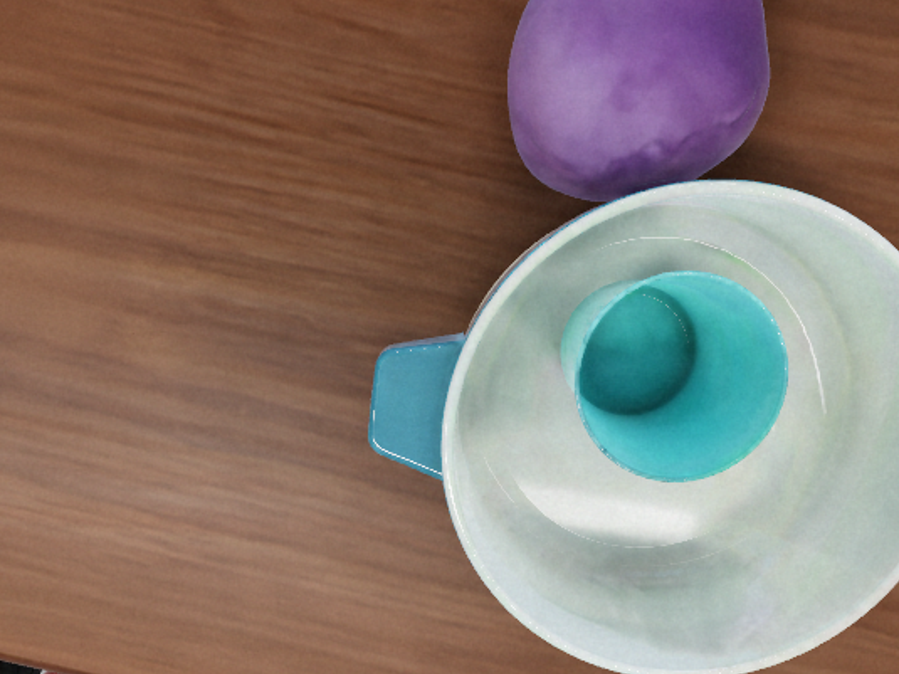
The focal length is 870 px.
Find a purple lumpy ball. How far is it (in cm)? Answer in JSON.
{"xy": [676, 49], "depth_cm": 19.2}
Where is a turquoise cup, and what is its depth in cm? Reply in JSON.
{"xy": [678, 370], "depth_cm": 26.0}
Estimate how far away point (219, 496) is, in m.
0.28
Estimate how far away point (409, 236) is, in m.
0.26
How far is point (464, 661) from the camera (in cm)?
29.2
